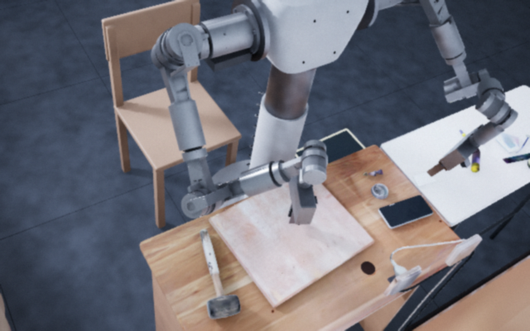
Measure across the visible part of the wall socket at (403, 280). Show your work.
Physical size ~ 11.0 cm
Opposite edges: (385, 290), (422, 271)
Size in pixels = sqrt((422 - 385)**2 + (290 - 271)**2) = 42 px
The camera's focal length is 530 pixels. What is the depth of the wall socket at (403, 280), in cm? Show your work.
Distance from the camera = focal length * physical size / size in pixels = 530 * 11.0 / 42 = 138.8 cm
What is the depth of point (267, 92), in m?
1.691
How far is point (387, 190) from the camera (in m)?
1.743
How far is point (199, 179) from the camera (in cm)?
141.3
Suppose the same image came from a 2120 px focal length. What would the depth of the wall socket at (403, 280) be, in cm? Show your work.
Distance from the camera = focal length * physical size / size in pixels = 2120 * 11.0 / 42 = 555.2 cm
